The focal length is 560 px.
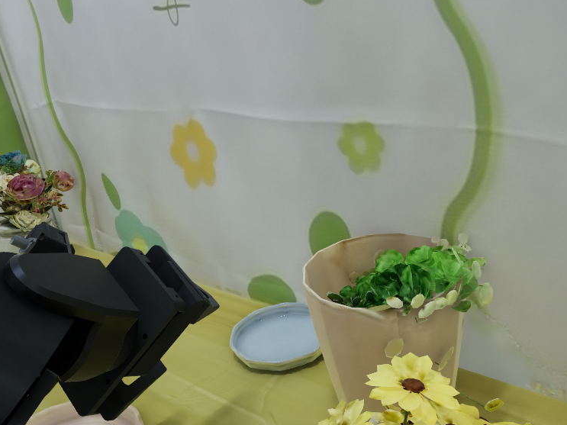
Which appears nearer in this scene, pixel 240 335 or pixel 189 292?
pixel 189 292

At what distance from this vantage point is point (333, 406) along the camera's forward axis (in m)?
0.490

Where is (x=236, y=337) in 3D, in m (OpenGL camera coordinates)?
(-0.049, -0.132, -0.601)

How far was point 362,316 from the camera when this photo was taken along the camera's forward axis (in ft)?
1.294

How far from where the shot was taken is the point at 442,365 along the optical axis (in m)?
0.407

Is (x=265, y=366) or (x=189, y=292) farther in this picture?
(x=265, y=366)

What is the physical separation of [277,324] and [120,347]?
28.2 centimetres

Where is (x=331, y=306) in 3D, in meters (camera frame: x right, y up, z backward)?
(0.035, -0.068, -0.407)

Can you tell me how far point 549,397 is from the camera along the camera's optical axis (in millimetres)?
459

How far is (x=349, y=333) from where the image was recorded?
0.408 metres

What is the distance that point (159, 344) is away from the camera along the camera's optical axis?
0.394 m

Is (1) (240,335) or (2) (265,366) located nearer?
(2) (265,366)

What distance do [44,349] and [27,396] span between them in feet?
0.078

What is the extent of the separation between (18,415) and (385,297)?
0.250 meters

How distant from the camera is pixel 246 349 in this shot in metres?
0.588

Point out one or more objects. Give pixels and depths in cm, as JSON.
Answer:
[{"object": "blue saucer", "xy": [270, 344], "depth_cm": 58.8}]

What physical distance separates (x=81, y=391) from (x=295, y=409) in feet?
0.614

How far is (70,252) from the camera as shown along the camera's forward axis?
0.427 metres
